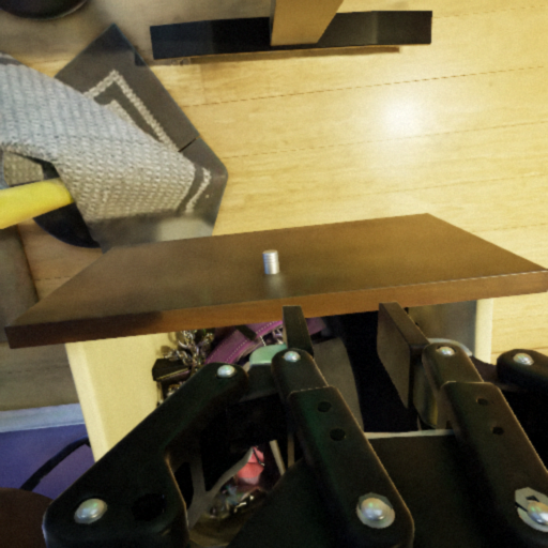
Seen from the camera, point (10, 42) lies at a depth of 43.4 in.
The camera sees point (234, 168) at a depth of 47.4 in.
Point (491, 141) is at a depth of 47.4 in.
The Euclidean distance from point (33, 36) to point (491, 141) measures 46.5 in.
